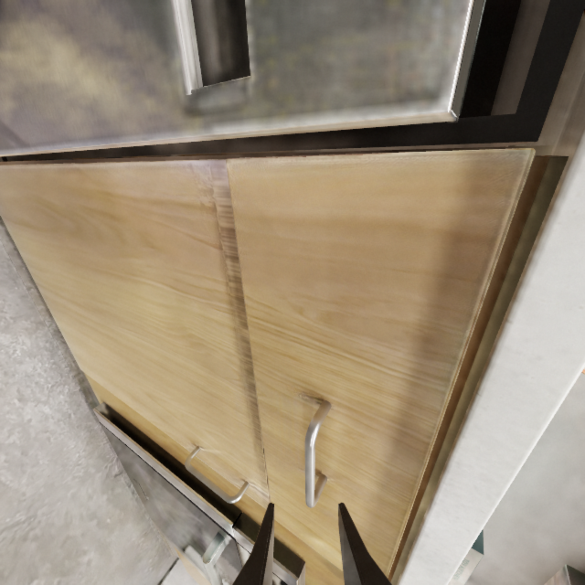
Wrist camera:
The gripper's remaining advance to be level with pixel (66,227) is 20.4 cm.
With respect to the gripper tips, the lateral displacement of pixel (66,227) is 30.4 cm left.
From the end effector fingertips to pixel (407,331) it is 10.8 cm.
